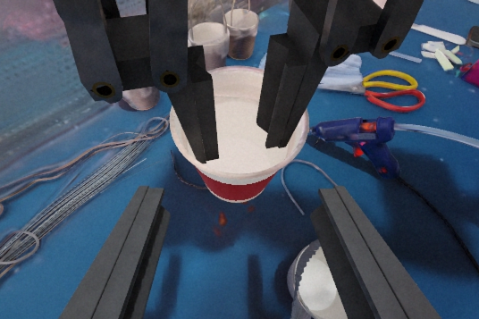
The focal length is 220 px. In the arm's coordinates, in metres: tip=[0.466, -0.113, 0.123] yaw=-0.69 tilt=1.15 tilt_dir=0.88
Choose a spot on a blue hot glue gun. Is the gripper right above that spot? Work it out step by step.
Blue hot glue gun: at (365, 137)
Going straight down, the gripper lands at: (234, 243)
Gap right in the picture ≈ 0.170 m
Gap up in the picture ≈ 0.121 m
Picture right, in the arm's axes = (cos(yaw), sin(yaw)) = (cos(-0.69), sin(-0.69)) = (0.771, -0.637)
Picture up, in the arm's axes = (-sin(yaw), cos(yaw)) = (0.637, 0.771)
Move = gap right * picture right + gap up * picture up = 0.170 * (0.771, -0.637) + 0.121 * (0.637, 0.771) = (0.208, -0.015) m
Goal = tip + move = (0.466, -0.113) + (0.208, -0.015) = (0.674, -0.128) m
Distance to move = sqrt(0.208^2 + (-0.015)^2) = 0.209 m
Lined up (within 0.02 m)? 0.209 >= 0.02, so no
